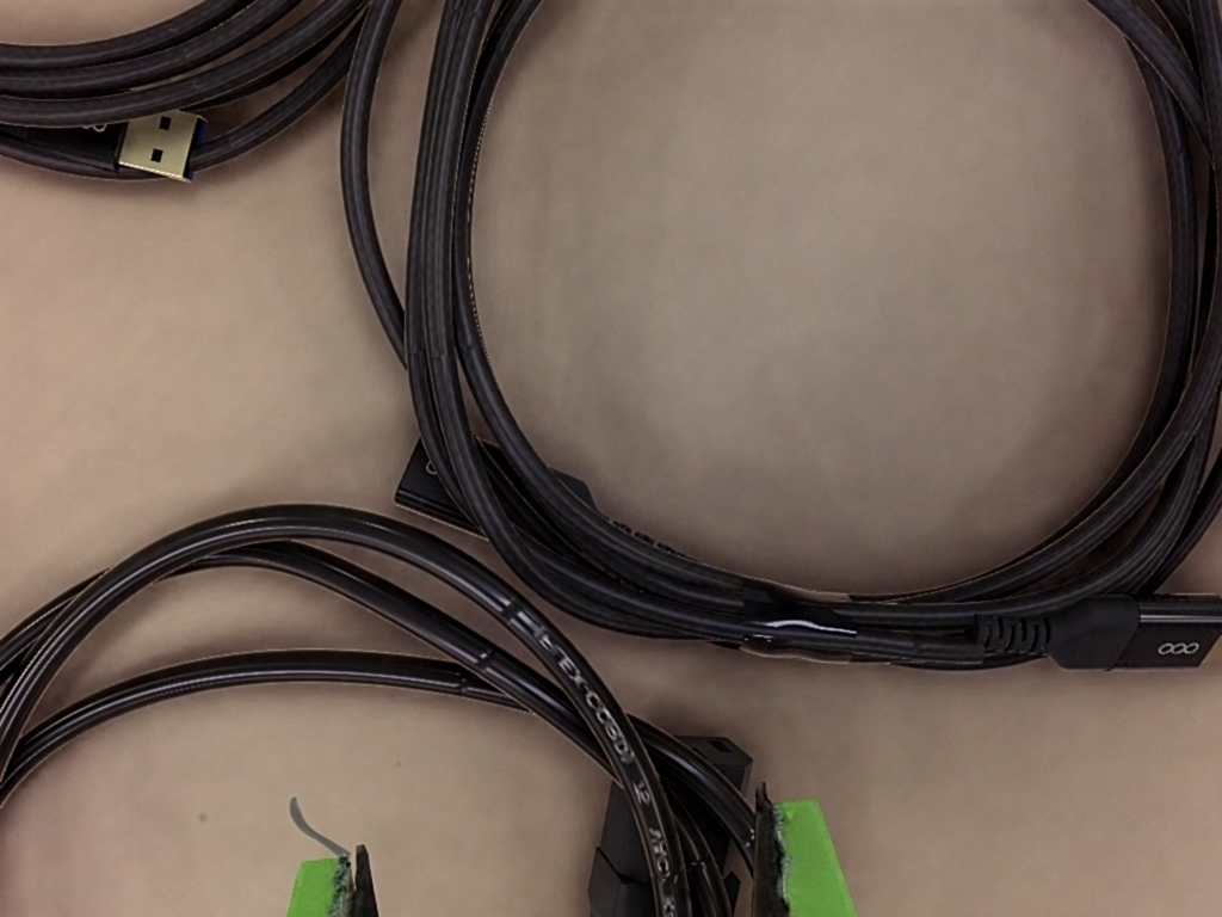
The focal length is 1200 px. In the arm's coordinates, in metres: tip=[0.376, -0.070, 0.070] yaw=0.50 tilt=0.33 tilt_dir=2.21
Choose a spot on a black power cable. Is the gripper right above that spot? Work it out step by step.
Black power cable: pixel (672, 837)
Where the gripper would land: (581, 738)
Error right in the image ≈ 0.015 m
Error up in the image ≈ -0.010 m
Image right, in the arm's axes = (cos(yaw), sin(yaw)) = (cos(0.50), sin(0.50)) = (0.878, 0.479)
Image up, in the arm's axes = (-sin(yaw), cos(yaw)) = (-0.479, 0.878)
Move = error right * image right + error up * image up = 0.015 * (0.878, 0.479) + (-0.010) * (-0.479, 0.878) = (0.018, -0.002) m
New position = tip + move = (0.376, -0.070) + (0.018, -0.002) = (0.394, -0.072) m
Distance to move = sqrt(0.018^2 + (-0.002)^2) = 0.018 m
Lined up (within 0.02 m)? 0.018 < 0.02, so yes
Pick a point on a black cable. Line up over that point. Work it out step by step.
Black cable: pixel (1086, 628)
Where the gripper would land: (581, 738)
Error right in the image ≈ 0.091 m
Error up in the image ≈ 0.014 m
Image right, in the arm's axes = (cos(yaw), sin(yaw)) = (cos(0.50), sin(0.50)) = (0.878, 0.479)
Image up, in the arm's axes = (-sin(yaw), cos(yaw)) = (-0.479, 0.878)
Move = error right * image right + error up * image up = 0.091 * (0.878, 0.479) + 0.014 * (-0.479, 0.878) = (0.073, 0.056) m
New position = tip + move = (0.376, -0.070) + (0.073, 0.056) = (0.449, -0.014) m
Distance to move = sqrt(0.073^2 + 0.056^2) = 0.092 m
Lined up before moving (within 0.02 m)? 0.092 >= 0.02, so no
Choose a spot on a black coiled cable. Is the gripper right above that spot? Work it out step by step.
Black coiled cable: pixel (49, 111)
Where the gripper would land: (581, 738)
Error right in the image ≈ -0.080 m
Error up in the image ≈ 0.123 m
Image right, in the arm's axes = (cos(yaw), sin(yaw)) = (cos(0.50), sin(0.50)) = (0.878, 0.479)
Image up, in the arm's axes = (-sin(yaw), cos(yaw)) = (-0.479, 0.878)
Move = error right * image right + error up * image up = -0.080 * (0.878, 0.479) + 0.123 * (-0.479, 0.878) = (-0.129, 0.070) m
New position = tip + move = (0.376, -0.070) + (-0.129, 0.070) = (0.247, 0.000) m
Distance to move = sqrt((-0.129)^2 + 0.070^2) = 0.147 m
Lined up (within 0.02 m)? 0.147 >= 0.02, so no
